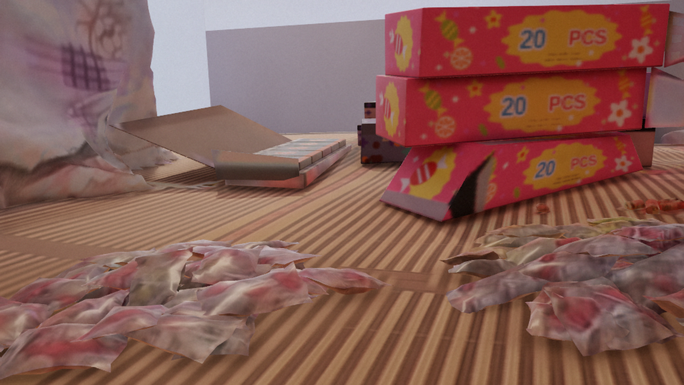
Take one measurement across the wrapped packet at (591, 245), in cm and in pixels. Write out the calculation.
True size ~ 3.8 cm
Edge pixels: (561, 245), (649, 245)
Apparent size = 649 - 561 = 88 px
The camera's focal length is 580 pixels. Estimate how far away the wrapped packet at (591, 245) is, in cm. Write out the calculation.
Depth = focal length * true size / apparent size = 580 * 3.8 / 88 = 25.0 cm
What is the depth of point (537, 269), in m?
0.259
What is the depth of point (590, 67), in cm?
43.8
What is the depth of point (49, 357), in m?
0.200
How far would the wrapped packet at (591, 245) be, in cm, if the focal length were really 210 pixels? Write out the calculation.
Depth = focal length * true size / apparent size = 210 * 3.8 / 88 = 9.1 cm
